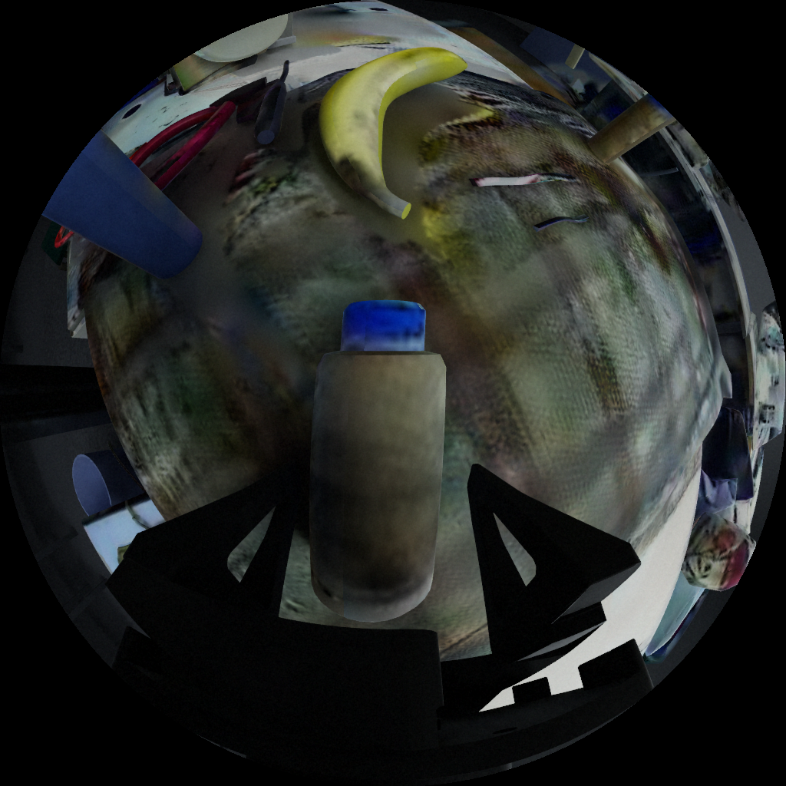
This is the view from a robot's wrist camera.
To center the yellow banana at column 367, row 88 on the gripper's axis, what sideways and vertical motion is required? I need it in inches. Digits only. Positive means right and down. [-0.4, -7.7]
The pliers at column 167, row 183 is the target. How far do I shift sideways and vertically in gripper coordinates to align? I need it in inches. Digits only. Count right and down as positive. [-4.8, -6.0]
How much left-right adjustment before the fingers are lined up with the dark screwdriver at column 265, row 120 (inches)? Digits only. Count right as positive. -2.8
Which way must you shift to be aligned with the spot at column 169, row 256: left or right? left
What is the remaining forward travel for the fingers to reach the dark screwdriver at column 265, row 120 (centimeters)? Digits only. 6.4
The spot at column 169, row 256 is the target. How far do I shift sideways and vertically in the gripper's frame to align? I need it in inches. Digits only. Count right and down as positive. [-4.1, -4.0]
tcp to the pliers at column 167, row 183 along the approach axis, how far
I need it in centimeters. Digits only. 3.7
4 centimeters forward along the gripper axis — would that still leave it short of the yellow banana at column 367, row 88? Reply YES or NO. YES
